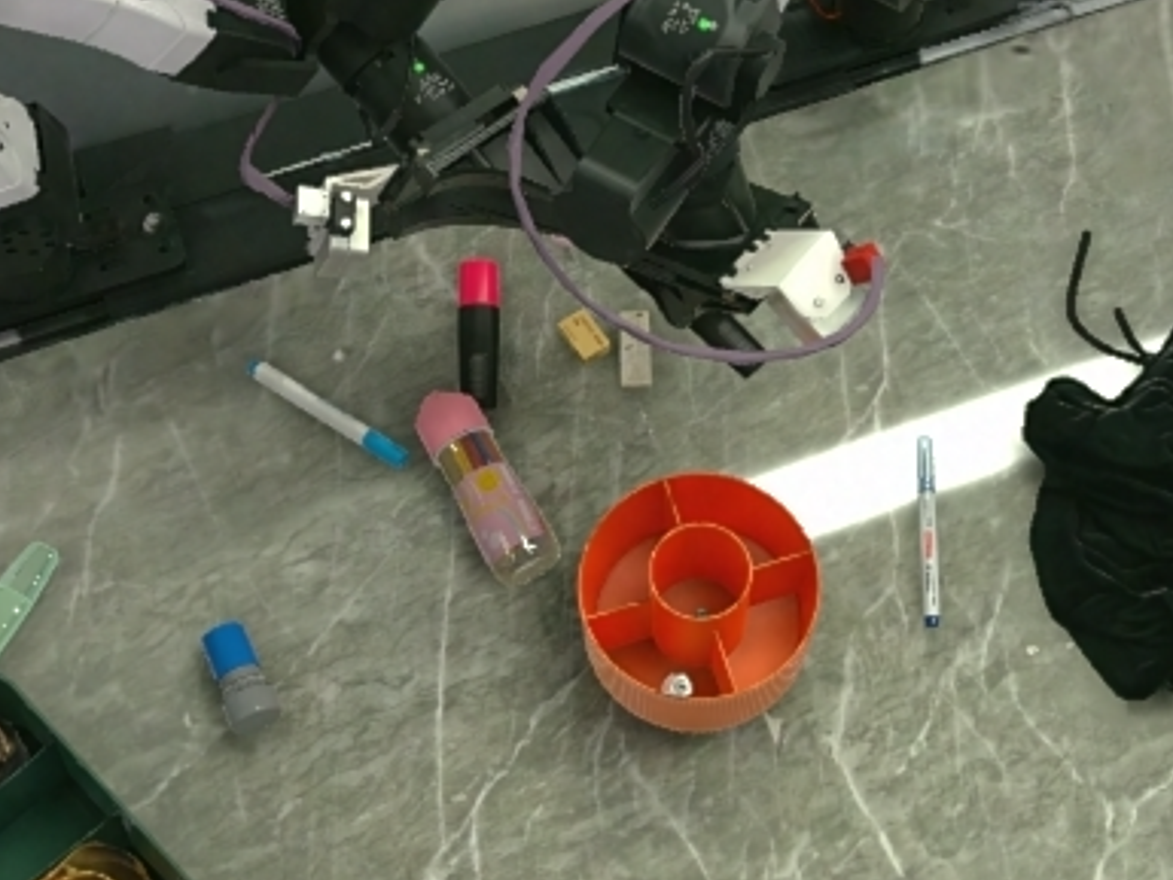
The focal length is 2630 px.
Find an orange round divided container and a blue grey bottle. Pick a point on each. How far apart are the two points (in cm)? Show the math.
Orange round divided container: at (650, 628), depth ~ 166.5 cm
Blue grey bottle: at (245, 714), depth ~ 162.3 cm
Gap in the image plane ~ 25.0 cm
Depth gap = 166.5 - 162.3 = 4.2 cm
Total distance = sqrt(gap in the image plane**2 + depth gap**2) = sqrt(25.0**2 + 4.2**2) = 25.4 cm
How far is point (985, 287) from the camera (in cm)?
183.0
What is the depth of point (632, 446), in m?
1.755
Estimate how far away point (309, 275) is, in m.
1.780
